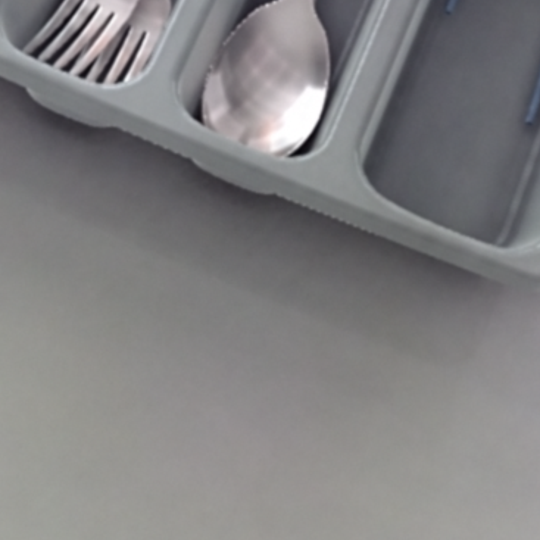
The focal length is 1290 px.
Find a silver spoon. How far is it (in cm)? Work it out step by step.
Pixel: (289, 74)
Endpoints: (238, 25), (329, 62)
Size in the image = √((329 − 238)² + (62 − 25)²) = 98 px
Physical size ≈ 3.6 cm
Distance = focal length × physical size ÷ size in the image = 1290 × 3.6 ÷ 98 = 47.4 cm
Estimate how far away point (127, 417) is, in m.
0.46
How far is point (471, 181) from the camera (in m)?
0.49
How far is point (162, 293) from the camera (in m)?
0.47
